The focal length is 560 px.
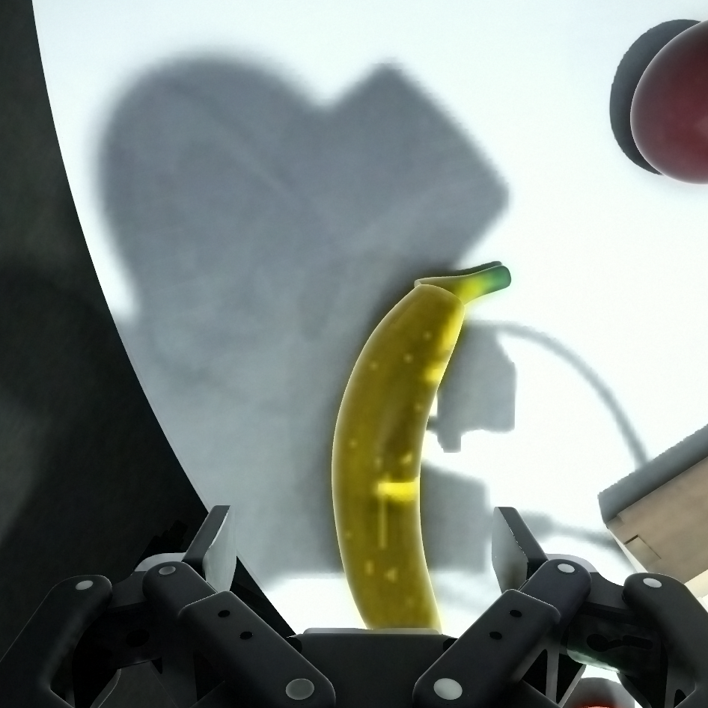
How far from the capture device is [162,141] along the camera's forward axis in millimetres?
222

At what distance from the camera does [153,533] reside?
1.056 m

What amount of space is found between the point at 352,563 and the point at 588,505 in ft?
0.363

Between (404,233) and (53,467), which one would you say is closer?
(404,233)

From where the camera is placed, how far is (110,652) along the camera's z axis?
0.131 metres

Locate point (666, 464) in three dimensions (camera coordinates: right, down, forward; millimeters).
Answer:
(138, 49, 245)

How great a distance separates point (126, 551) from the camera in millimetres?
1063

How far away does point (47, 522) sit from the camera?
1053mm

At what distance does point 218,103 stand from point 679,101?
0.165 m

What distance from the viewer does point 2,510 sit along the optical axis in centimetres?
104.9

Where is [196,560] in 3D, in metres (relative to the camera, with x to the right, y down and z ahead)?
(-0.042, 0.055, 0.146)

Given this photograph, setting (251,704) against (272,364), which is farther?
(272,364)

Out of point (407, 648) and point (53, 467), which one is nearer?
point (407, 648)

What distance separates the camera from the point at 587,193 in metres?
0.225

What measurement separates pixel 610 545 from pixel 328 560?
12.8 centimetres

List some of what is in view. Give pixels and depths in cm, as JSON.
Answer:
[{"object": "yellow toy banana", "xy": [368, 447], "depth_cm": 20.4}]

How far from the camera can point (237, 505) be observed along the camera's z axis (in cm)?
24.9

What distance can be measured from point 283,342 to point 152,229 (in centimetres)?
7.0
